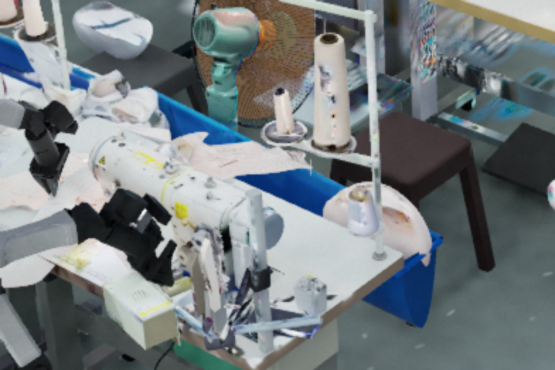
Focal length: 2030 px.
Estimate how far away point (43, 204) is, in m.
5.05
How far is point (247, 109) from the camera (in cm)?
541.2
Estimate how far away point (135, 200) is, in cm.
425.1
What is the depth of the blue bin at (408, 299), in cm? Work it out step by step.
True span ≈ 24.0 cm
Edge pixels: (391, 314), (433, 231)
Span in pixels = sqrt((433 - 391)^2 + (314 - 231)^2) = 93 px
Distance = focal length * true span / span in pixels = 2030 * 24.0 / 93 = 523.9 cm
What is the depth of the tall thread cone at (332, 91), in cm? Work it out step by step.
True span ≈ 27.9 cm
Edge pixels: (332, 34), (332, 151)
Span in pixels = 151 - 34 = 117 px
Distance = focal length * true span / span in pixels = 2030 * 27.9 / 117 = 484.1 cm
